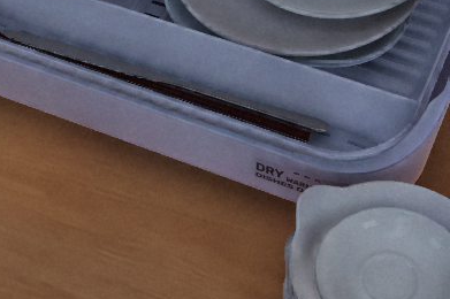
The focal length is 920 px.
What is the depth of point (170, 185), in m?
0.64
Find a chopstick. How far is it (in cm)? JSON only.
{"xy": [173, 91], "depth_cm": 63.5}
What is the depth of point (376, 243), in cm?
54.1
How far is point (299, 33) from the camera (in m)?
0.63
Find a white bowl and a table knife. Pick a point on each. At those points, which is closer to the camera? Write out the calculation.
White bowl: at (317, 213), depth ≈ 53.4 cm
Table knife: at (248, 104), depth ≈ 62.3 cm
Compare the depths: 53.4 < 62.3
Closer: white bowl
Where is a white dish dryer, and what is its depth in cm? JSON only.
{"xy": [76, 106], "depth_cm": 62.8}
